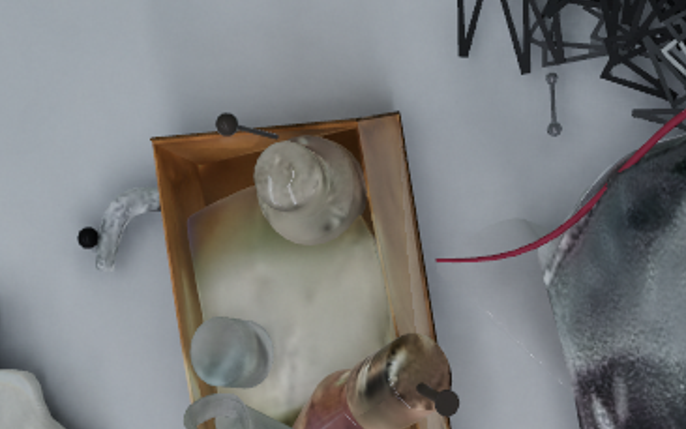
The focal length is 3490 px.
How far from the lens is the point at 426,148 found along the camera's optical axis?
37.96 inches

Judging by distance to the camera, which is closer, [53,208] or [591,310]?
[591,310]

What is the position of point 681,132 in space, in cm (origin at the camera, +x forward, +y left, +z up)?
(94.9, -9.2, 2.2)

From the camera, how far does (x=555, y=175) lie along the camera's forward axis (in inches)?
37.60

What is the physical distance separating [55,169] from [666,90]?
0.175 meters

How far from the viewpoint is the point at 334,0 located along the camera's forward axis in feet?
3.206

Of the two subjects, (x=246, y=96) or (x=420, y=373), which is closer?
(x=420, y=373)

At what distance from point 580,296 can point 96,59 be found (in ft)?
0.541

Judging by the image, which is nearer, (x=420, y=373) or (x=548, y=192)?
(x=420, y=373)

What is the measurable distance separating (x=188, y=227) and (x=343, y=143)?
55 millimetres

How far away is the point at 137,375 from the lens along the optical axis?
0.972 m

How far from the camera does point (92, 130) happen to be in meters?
0.987

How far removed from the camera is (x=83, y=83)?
3.246ft

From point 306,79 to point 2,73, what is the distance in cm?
8.9

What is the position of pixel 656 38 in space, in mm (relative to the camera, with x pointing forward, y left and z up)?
(949, -85, 48)

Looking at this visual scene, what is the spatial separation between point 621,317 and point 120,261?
151 millimetres

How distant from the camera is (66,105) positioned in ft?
3.246

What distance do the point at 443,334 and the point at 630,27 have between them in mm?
98

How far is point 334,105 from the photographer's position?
97.2 centimetres

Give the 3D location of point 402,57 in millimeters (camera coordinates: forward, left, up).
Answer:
(970, -16, 44)

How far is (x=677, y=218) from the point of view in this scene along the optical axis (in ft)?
2.945
